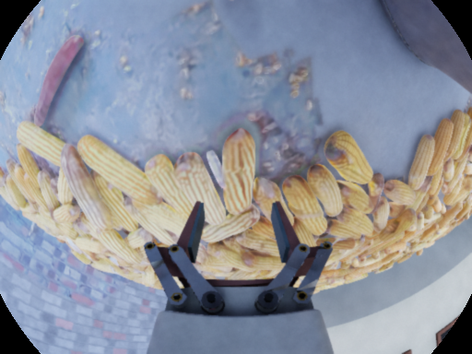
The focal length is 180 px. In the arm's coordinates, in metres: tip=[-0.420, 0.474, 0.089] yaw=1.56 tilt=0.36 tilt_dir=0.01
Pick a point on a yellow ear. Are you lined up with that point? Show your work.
Yellow ear: pixel (91, 146)
Going straight down, the gripper lands at: (237, 160)
Error right in the image ≈ -0.227 m
Error up in the image ≈ 0.030 m
Image right, in the arm's axes = (cos(yaw), sin(yaw)) = (cos(1.56), sin(1.56)) = (0.011, 1.000)
Image up, in the arm's axes = (-sin(yaw), cos(yaw)) = (-1.000, 0.011)
Move = error right × image right + error up × image up = -0.227 × (0.011, 1.000) + 0.030 × (-1.000, 0.011) = (-0.032, -0.227) m
New position = tip + move = (-0.420, 0.474) + (-0.032, -0.227) = (-0.452, 0.247) m
Length of the move = √((-0.032)² + (-0.227)²) = 0.229 m
Lined up (within 0.02 m)? 0.229 ≥ 0.02, so no
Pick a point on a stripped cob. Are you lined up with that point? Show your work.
Stripped cob: pixel (41, 115)
Going straight down, the gripper lands at: (237, 160)
Error right in the image ≈ -0.329 m
Error up in the image ≈ 0.106 m
Image right, in the arm's axes = (cos(yaw), sin(yaw)) = (cos(1.56), sin(1.56)) = (0.011, 1.000)
Image up, in the arm's axes = (-sin(yaw), cos(yaw)) = (-1.000, 0.011)
Move = error right × image right + error up × image up = -0.329 × (0.011, 1.000) + 0.106 × (-1.000, 0.011) = (-0.110, -0.328) m
New position = tip + move = (-0.420, 0.474) + (-0.110, -0.328) = (-0.530, 0.146) m
Length of the move = √((-0.110)² + (-0.328)²) = 0.346 m
Lined up (within 0.02 m)? 0.346 ≥ 0.02, so no
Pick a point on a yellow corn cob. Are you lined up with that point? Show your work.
Yellow corn cob: pixel (300, 190)
Going straight down, the gripper lands at: (237, 160)
Error right in the image ≈ 0.104 m
Error up in the image ≈ -0.066 m
Image right, in the arm's axes = (cos(yaw), sin(yaw)) = (cos(1.56), sin(1.56)) = (0.011, 1.000)
Image up, in the arm's axes = (-sin(yaw), cos(yaw)) = (-1.000, 0.011)
Move = error right × image right + error up × image up = 0.104 × (0.011, 1.000) + (-0.066) × (-1.000, 0.011) = (0.067, 0.103) m
New position = tip + move = (-0.420, 0.474) + (0.067, 0.103) = (-0.353, 0.577) m
Length of the move = √(0.067² + 0.103²) = 0.123 m
Lined up (within 0.02 m)? 0.123 ≥ 0.02, so no
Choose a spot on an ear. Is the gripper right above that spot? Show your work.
Ear: pixel (52, 143)
Going straight down, the gripper lands at: (237, 160)
Error right in the image ≈ -0.339 m
Error up in the image ≈ 0.048 m
Image right, in the arm's axes = (cos(yaw), sin(yaw)) = (cos(1.56), sin(1.56)) = (0.011, 1.000)
Image up, in the arm's axes = (-sin(yaw), cos(yaw)) = (-1.000, 0.011)
Move = error right × image right + error up × image up = -0.339 × (0.011, 1.000) + 0.048 × (-1.000, 0.011) = (-0.052, -0.338) m
New position = tip + move = (-0.420, 0.474) + (-0.052, -0.338) = (-0.472, 0.136) m
Length of the move = √((-0.052)² + (-0.338)²) = 0.342 m
Lined up (within 0.02 m)? 0.342 ≥ 0.02, so no
